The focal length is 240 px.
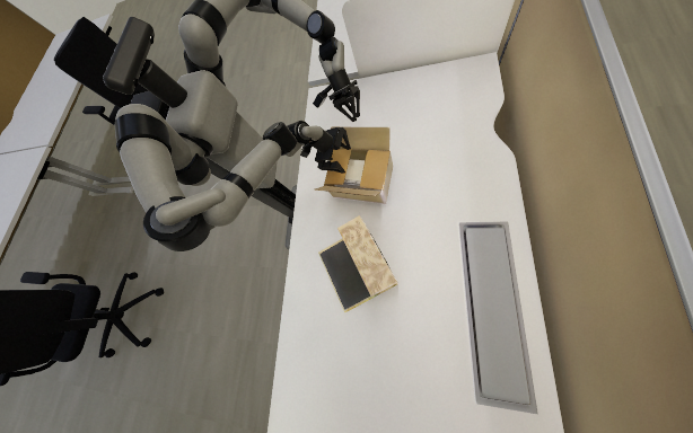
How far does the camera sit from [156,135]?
18.63 inches

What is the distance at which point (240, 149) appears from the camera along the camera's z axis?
2.515ft

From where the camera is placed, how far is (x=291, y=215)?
145.8 cm

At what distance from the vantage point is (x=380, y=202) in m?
0.849

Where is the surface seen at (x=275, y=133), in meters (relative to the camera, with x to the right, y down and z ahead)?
(-0.160, -0.188, 0.531)

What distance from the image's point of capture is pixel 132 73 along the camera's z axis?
1.568 ft

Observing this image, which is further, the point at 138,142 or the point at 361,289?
the point at 361,289

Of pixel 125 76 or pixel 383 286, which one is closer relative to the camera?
pixel 125 76

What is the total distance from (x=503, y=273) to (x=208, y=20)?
1.044m

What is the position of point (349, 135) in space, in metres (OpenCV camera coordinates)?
(0.009, -0.276, 0.803)

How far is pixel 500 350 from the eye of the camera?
649 millimetres

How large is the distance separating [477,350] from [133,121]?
98.8 cm

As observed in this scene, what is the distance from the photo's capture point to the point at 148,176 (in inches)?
16.93

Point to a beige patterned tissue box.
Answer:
[352, 283]

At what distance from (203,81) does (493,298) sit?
0.999m

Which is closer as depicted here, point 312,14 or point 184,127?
point 184,127

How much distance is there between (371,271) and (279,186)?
0.745m

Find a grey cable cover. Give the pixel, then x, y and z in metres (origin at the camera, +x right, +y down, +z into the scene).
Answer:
[487,303], at (0.409, 0.255, 0.687)

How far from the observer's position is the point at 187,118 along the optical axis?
22.70 inches
